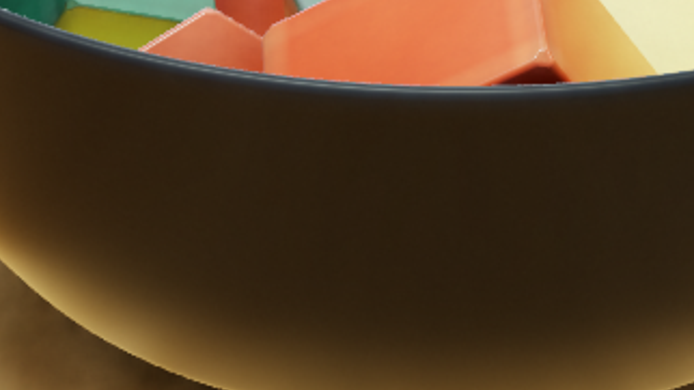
<question>How far into the scene is the point at 460,18, counting from the camera? No need to be exact.</question>
<answer>approximately 15 inches</answer>
<question>Measure how far the point at 460,18 and the point at 337,126 are from each other. No need to be exact.</question>
<answer>approximately 1 inch</answer>
<question>Looking at this photo, is the point at 52,339 farther from the camera than the point at 544,91? Reply YES or NO.</question>
<answer>YES</answer>
<question>What's the depth to the point at 257,61? No need to be exact.</question>
<answer>approximately 16 inches</answer>
<question>Camera distance of the point at 130,343? No need to be exact.</question>
<answer>approximately 16 inches</answer>
